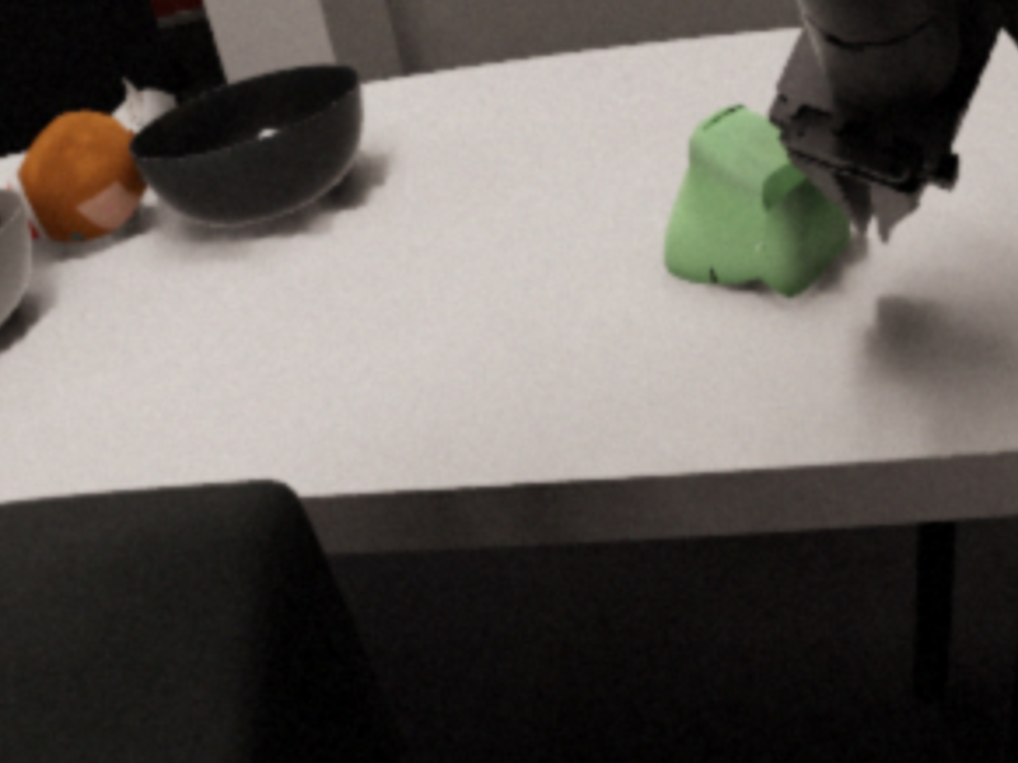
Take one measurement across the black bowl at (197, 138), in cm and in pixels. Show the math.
True span: about 15.3 cm
Edges: (147, 185), (363, 113)
Span in the image = sqrt((363 - 147)^2 + (185 - 113)^2) = 228 px
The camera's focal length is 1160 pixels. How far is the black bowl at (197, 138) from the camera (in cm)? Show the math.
Depth = focal length * true span / span in the image = 1160 * 15.3 / 228 = 77.8 cm
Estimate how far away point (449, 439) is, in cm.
50.7
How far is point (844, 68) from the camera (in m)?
0.403
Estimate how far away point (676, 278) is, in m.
0.590
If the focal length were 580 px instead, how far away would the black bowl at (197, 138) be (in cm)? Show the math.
Depth = focal length * true span / span in the image = 580 * 15.3 / 228 = 38.9 cm
